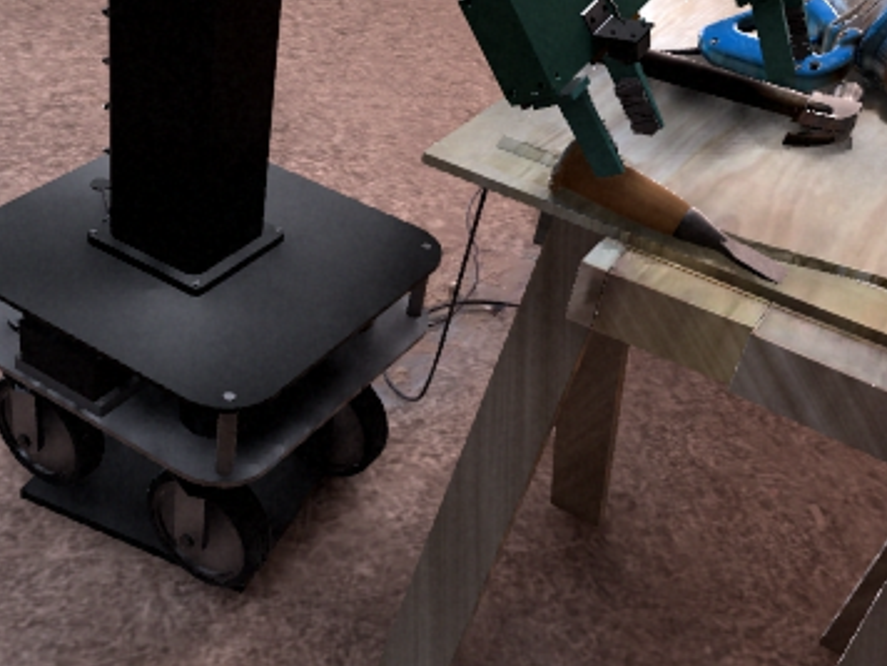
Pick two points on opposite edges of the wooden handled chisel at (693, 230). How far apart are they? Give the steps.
Real size: about 19.7 cm
Opposite edges: (556, 162), (784, 276)
Size in the image = sqrt((784 - 556)^2 + (276 - 162)^2) = 255 px
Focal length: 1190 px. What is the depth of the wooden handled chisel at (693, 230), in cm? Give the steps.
Depth = focal length * real size / size in the image = 1190 * 19.7 / 255 = 91.9 cm
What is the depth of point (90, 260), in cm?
140.8
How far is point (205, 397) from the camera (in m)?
1.233
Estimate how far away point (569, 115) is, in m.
0.897
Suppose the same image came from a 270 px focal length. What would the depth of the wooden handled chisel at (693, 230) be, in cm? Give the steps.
Depth = focal length * real size / size in the image = 270 * 19.7 / 255 = 20.9 cm
